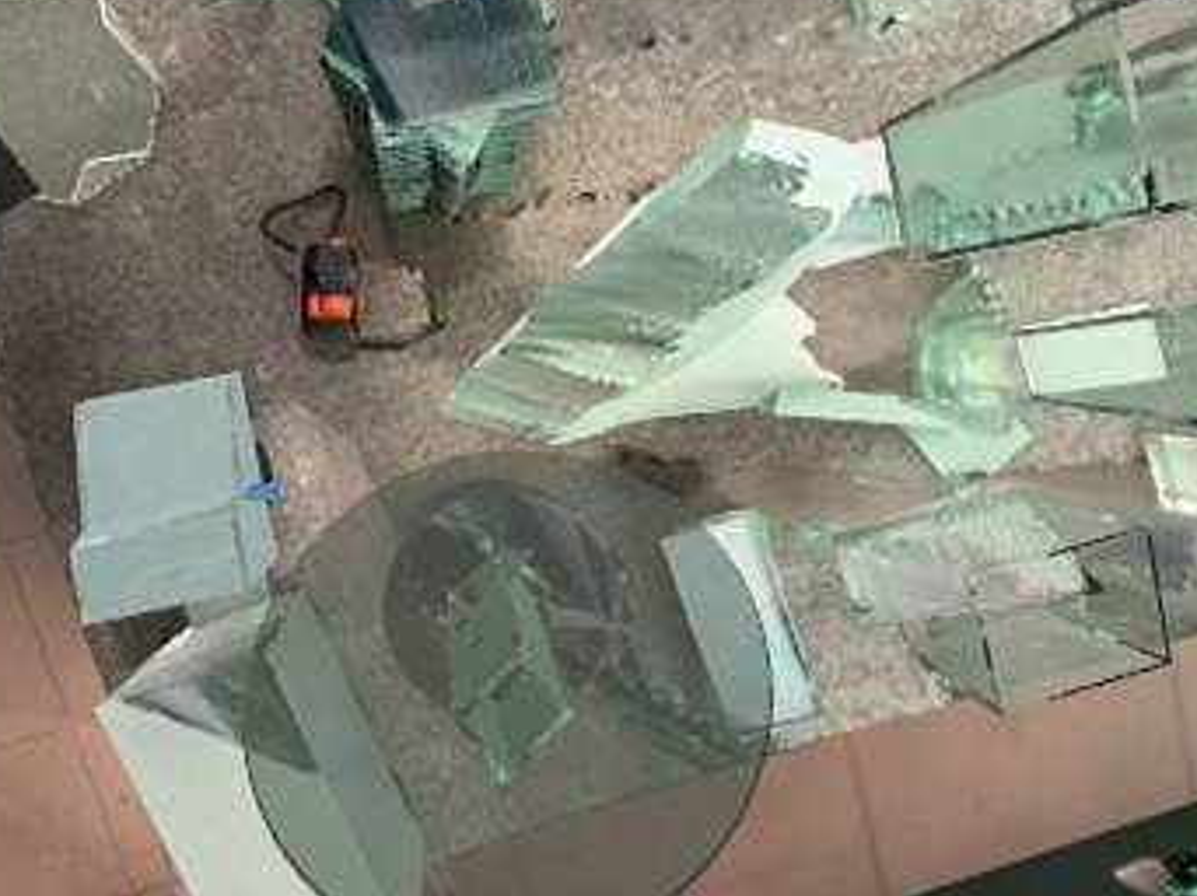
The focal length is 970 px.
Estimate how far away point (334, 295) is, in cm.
66.8
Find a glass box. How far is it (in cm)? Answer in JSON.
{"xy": [1195, 127], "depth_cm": 70.0}
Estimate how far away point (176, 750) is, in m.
0.578
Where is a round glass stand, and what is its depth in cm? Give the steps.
Pixel: (614, 740)
Edge pixels: (242, 705), (773, 705)
Size in pixels = 773 - 242 = 531 px
Real size ≈ 28.3 cm
Depth = focal length × real size / size in pixels = 970 × 28.3 / 531 = 51.7 cm
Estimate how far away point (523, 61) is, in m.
0.497
